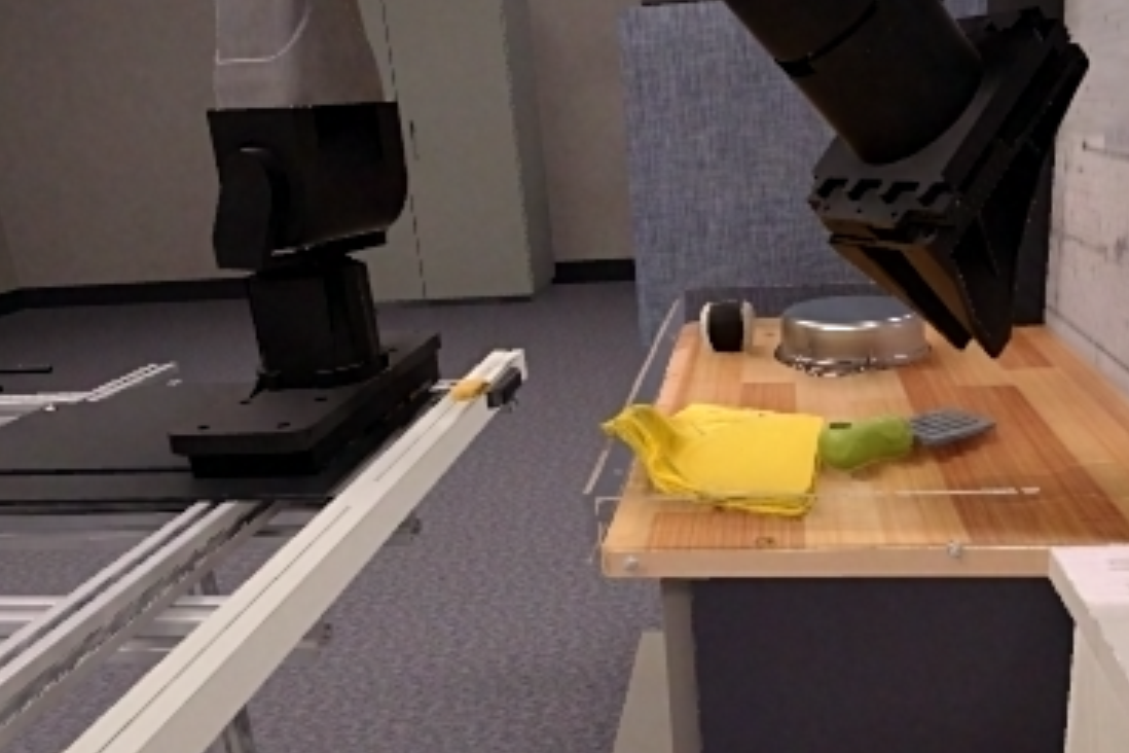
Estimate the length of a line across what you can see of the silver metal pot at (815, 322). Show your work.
Physical size ≈ 8.7 cm
Opposite edges: (780, 336), (925, 336)
Size in the image = 925 - 780 = 145 px
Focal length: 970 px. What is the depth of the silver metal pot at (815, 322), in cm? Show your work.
Distance from the camera = focal length · physical size / size in the image = 970 · 8.7 / 145 = 58.2 cm
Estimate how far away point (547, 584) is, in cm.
164.0
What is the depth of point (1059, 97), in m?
0.37
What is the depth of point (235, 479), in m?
0.46
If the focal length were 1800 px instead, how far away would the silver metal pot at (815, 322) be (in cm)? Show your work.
Distance from the camera = focal length · physical size / size in the image = 1800 · 8.7 / 145 = 108.0 cm
